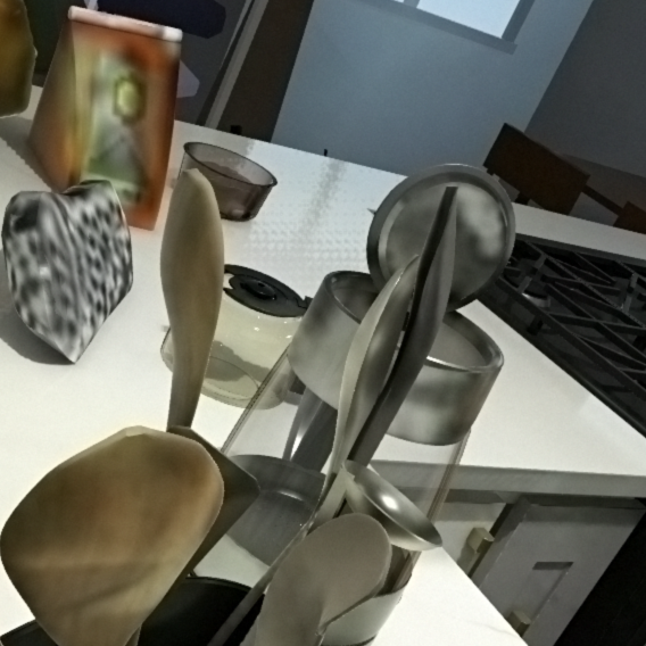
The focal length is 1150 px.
Q1. If you measured from the camera, how much farther would the orange container at (130, 79) be than the oven glove at (65, 240) in m?
A1. ~0.4 m.

Q2. If you measured from the camera, how much farther would the range grates at (590, 290) be than the point at (533, 448) in m?
A2. ~0.6 m.

Q3. If you measured from the camera, how much farther would the point at (644, 336) be than the point at (84, 435) in m?
A3. ~0.9 m.

Q4. If you measured from the camera, how much farther would the point at (80, 90) be than the wooden spoon at (119, 487) in m?
A4. ~1.0 m.

Q5. If you measured from the camera, how much farther would the point at (644, 463) be than the point at (34, 537) in m?
A5. ~1.1 m.

Q6. How far from the camera would you say the point at (536, 297) is in m?
A6. ~1.8 m.

Q7. How far would I have to move to get from the point at (533, 448) to the oven glove at (65, 240) in a straight line in m?
A7. ~0.6 m.

